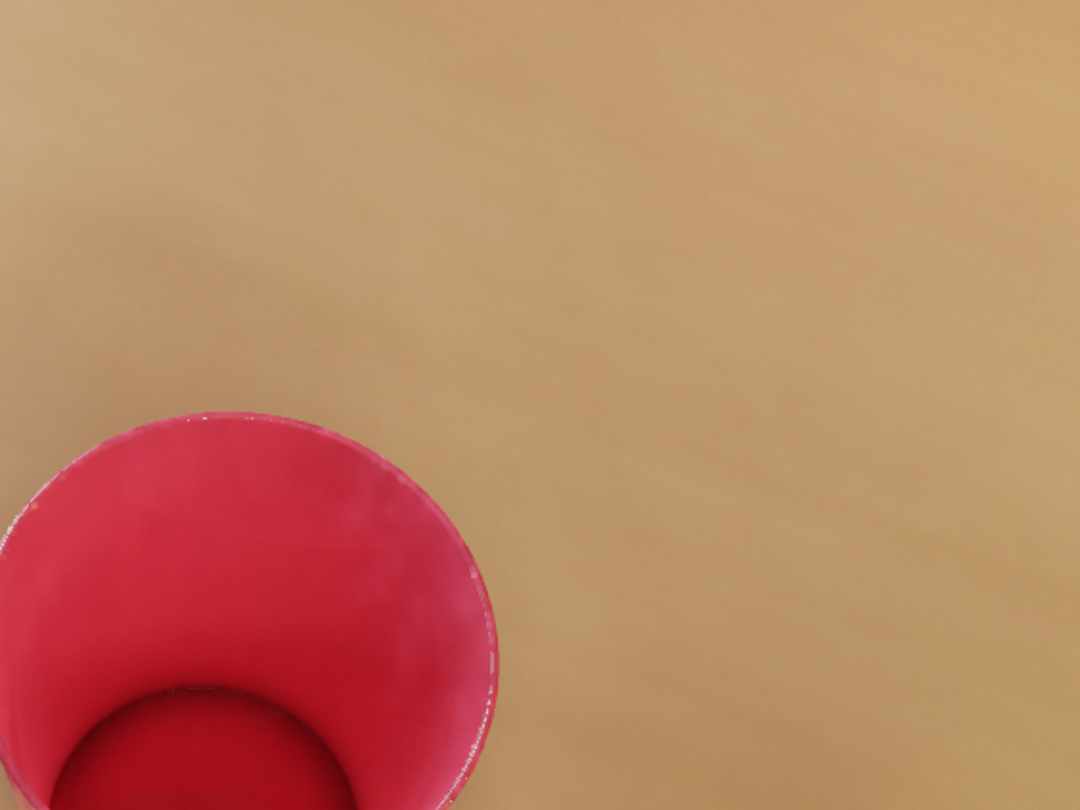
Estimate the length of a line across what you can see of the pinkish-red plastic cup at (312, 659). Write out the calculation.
Real size ~ 8.0 cm
Opposite edges: (7, 777), (488, 592)
Size in the image = sqrt((488 - 7)**2 + (777 - 592)**2) = 515 px
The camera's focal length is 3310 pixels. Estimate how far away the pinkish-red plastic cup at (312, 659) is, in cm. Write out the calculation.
Distance = focal length * real size / size in the image = 3310 * 8.0 / 515 = 51.4 cm
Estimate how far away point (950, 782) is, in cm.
55.5
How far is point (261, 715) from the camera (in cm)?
55.0
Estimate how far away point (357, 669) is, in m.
0.525
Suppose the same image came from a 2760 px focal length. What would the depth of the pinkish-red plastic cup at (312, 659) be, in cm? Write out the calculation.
Distance = focal length * real size / size in the image = 2760 * 8.0 / 515 = 42.9 cm
